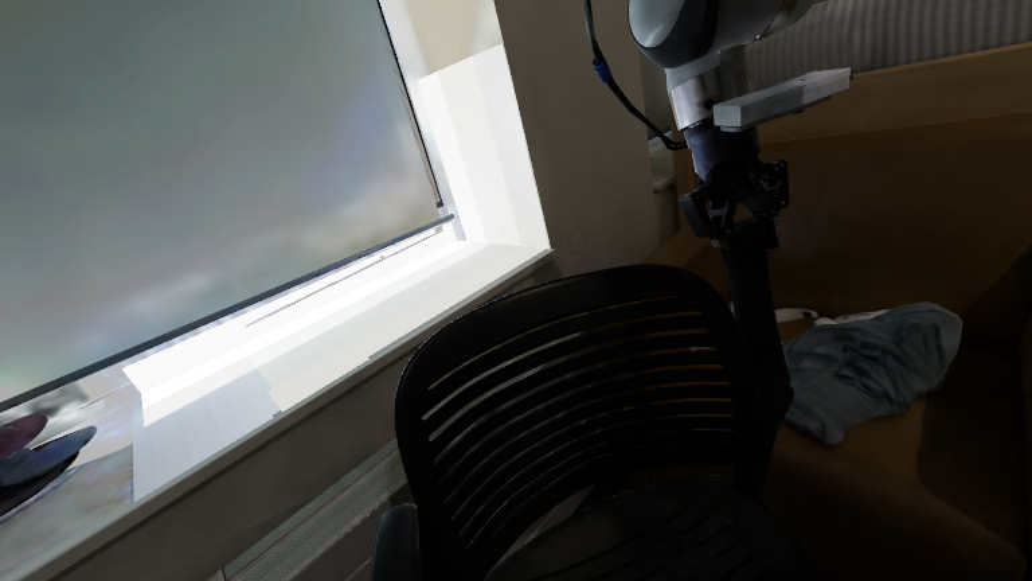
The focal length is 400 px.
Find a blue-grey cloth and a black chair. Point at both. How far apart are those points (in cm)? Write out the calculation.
Blue-grey cloth: at (853, 379), depth: about 77.8 cm
Black chair: at (763, 409), depth: about 56.3 cm
Gap in the image plane: about 30.5 cm
Depth gap = 77.8 - 56.3 = 21.5 cm
Distance = sqrt(gap in the image plane^2 + depth gap^2) = sqrt(30.5^2 + 21.5^2) = 37.3 cm
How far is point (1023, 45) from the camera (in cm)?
82.8
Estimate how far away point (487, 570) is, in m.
0.559
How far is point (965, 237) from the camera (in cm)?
82.9
